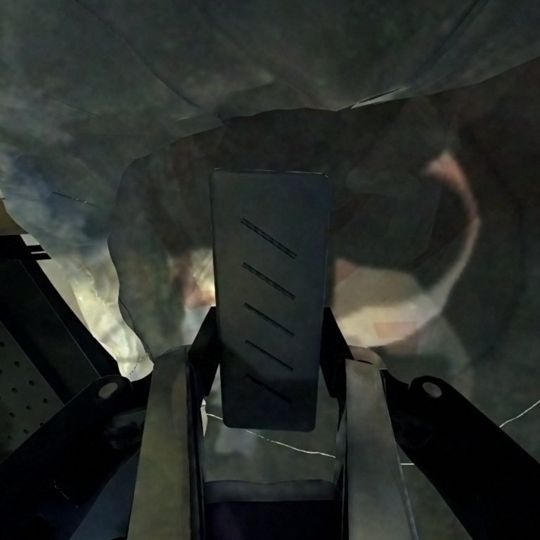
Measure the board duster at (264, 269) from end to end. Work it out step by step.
True size ≈ 12.1 cm
Edge pixels: (257, 429), (270, 170)
Size in pixels = √((270 − 257)² + (429 − 170)²) = 259 px
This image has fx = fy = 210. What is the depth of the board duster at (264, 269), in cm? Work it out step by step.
Depth = focal length × true size / size in pixels = 210 × 12.1 / 259 = 9.8 cm
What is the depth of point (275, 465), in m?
0.157
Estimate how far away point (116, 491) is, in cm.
28.7
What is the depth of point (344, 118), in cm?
15.4
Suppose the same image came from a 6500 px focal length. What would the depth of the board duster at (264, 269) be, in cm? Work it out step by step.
Depth = focal length × true size / size in pixels = 6500 × 12.1 / 259 = 303.7 cm
